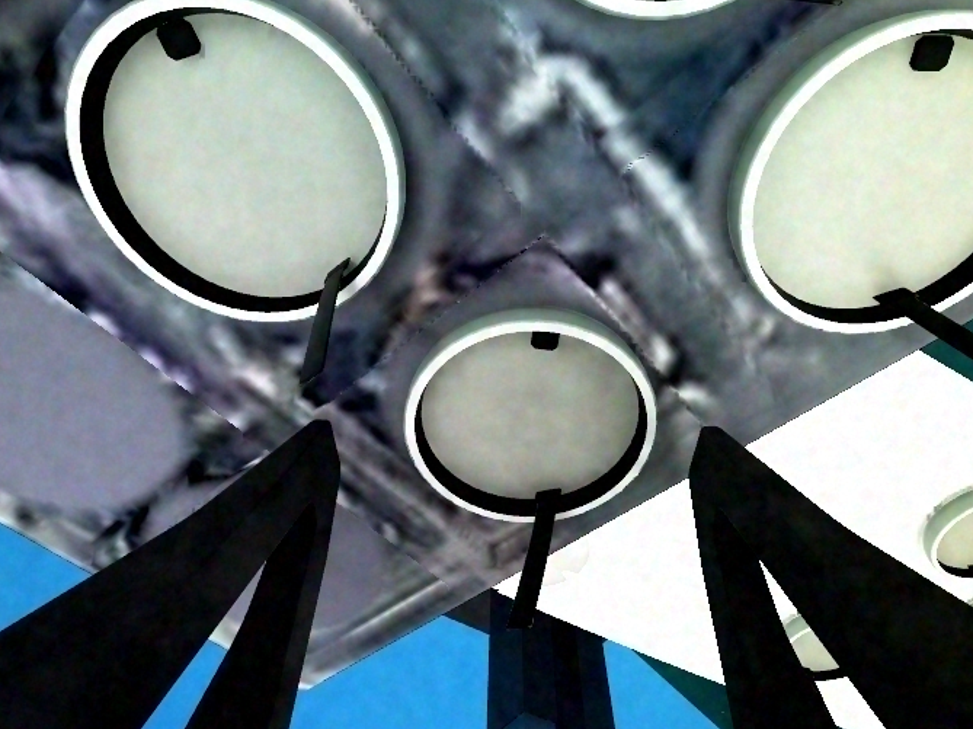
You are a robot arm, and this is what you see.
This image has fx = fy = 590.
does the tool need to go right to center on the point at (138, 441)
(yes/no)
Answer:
No.
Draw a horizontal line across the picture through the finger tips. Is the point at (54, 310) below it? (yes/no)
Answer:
No.
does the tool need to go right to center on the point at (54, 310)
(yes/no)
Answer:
No.
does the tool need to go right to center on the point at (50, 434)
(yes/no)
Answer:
No.
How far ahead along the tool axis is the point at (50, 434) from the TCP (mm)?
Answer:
9mm.
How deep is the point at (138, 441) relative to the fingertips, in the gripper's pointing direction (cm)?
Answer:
0.9cm.
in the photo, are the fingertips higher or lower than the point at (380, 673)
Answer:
Higher.
